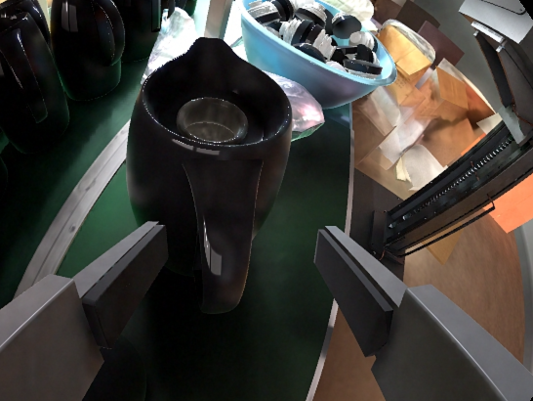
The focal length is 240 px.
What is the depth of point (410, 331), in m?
0.029
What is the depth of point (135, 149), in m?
0.110
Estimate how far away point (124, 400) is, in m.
0.102
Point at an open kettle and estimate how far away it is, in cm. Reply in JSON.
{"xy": [192, 181], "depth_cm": 9.7}
